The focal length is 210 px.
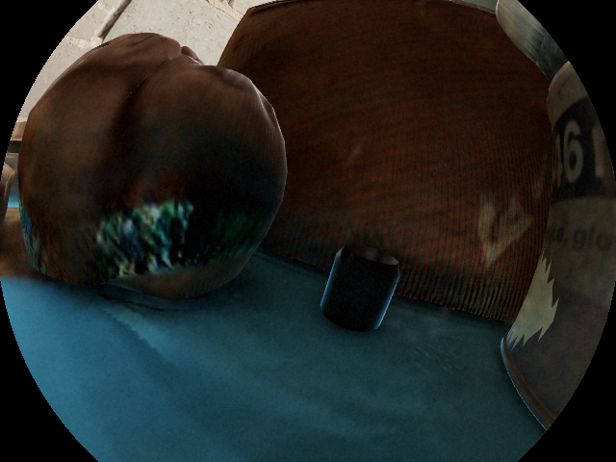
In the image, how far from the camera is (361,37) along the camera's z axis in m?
0.102

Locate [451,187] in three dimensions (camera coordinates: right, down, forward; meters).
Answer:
(0.075, -0.023, 0.093)

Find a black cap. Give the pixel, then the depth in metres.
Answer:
(350, 294), 0.068 metres

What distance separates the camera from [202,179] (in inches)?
1.68

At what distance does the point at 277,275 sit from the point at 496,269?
12.0 centimetres

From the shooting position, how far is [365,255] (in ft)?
0.232

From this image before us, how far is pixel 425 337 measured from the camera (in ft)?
0.229

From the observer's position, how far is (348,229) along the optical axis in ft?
0.376

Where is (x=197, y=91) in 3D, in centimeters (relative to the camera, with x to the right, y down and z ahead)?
(-2.6, -3.3, 3.9)

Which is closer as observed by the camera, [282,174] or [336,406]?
[336,406]

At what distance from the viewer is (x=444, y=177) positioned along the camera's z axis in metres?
0.095

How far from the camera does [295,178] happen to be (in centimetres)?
12.4

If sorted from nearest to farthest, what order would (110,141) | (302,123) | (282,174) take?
(110,141), (282,174), (302,123)

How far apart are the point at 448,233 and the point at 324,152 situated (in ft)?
0.266

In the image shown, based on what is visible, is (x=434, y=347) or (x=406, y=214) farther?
(x=406, y=214)

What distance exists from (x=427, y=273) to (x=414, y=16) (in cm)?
18.0

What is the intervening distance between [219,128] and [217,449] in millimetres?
63

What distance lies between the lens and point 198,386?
0.033 metres
